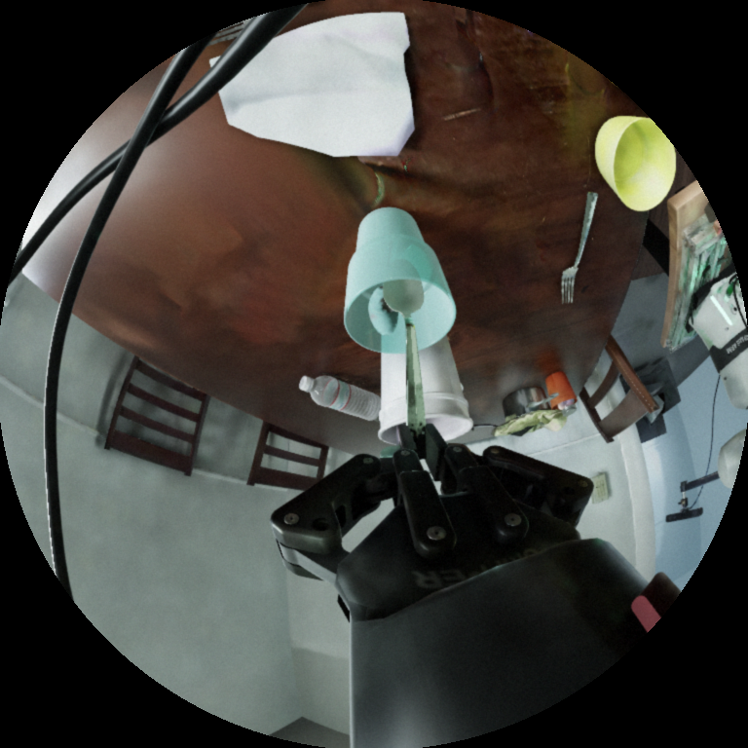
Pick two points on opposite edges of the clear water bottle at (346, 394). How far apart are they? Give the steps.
Physical span ~ 6.0 cm
Edge pixels: (341, 411), (350, 384)
Span in pixels = sqrt((350 - 341)**2 + (411 - 384)**2) = 28 px
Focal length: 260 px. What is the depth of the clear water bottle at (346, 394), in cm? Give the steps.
Depth = focal length * physical span / span in pixels = 260 * 6.0 / 28 = 55.7 cm
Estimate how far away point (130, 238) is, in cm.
20.3
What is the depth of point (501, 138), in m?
0.15
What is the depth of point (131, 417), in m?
0.69
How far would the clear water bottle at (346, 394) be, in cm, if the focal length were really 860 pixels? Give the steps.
Depth = focal length * physical span / span in pixels = 860 * 6.0 / 28 = 184.3 cm
